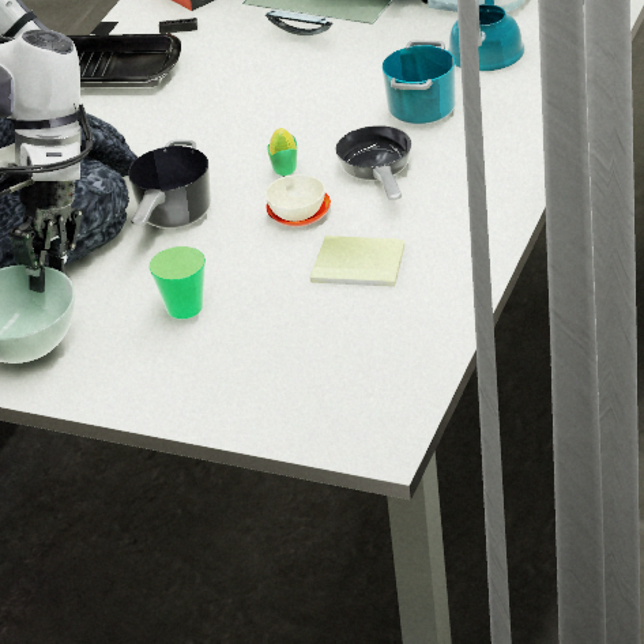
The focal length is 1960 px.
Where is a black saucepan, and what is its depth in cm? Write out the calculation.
Position in the image: (174, 195)
Edge pixels: (130, 186), (209, 181)
Apparent size = sqrt((209 - 130)^2 + (186 - 181)^2) = 79 px
Physical size ≈ 11.5 cm
Depth = focal length * physical size / apparent size = 1960 * 11.5 / 79 = 285.3 cm
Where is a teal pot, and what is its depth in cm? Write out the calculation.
Position in the image: (422, 95)
Edge pixels: (383, 81), (456, 81)
Apparent size = 456 - 383 = 73 px
Physical size ≈ 11.0 cm
Depth = focal length * physical size / apparent size = 1960 * 11.0 / 73 = 295.3 cm
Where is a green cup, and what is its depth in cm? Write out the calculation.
Position in the image: (184, 287)
Edge pixels: (176, 246), (176, 318)
Apparent size = 318 - 246 = 72 px
Physical size ≈ 10.0 cm
Depth = focal length * physical size / apparent size = 1960 * 10.0 / 72 = 272.2 cm
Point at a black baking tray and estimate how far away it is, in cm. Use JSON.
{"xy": [104, 71], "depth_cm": 328.7}
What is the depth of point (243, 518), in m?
3.475
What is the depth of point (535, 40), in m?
3.186
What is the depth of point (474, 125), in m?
1.179
